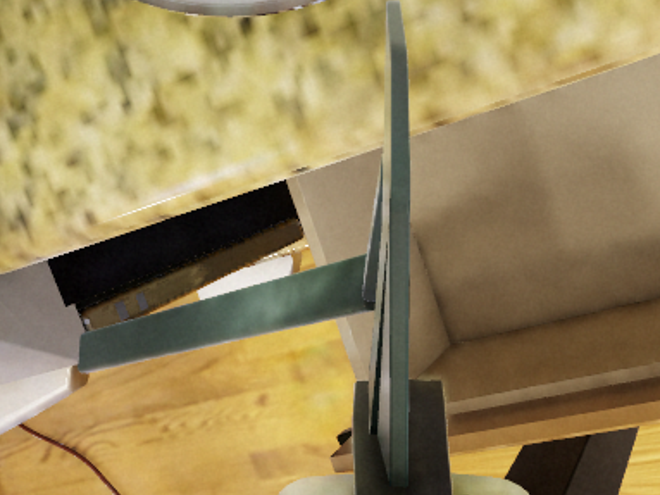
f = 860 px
So how far away from us is the spot at pixel (340,276) in this picture? I need it in inches. Answer in JSON. -> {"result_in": 9.8}
Who is nearer to the camera, the spot at pixel (397,319) or the spot at pixel (523,380)? Answer in JSON. -> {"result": "spot at pixel (397,319)"}
Is the spot at pixel (49,45) more remote from the camera than the spot at pixel (486,480)? Answer in JSON. -> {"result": true}
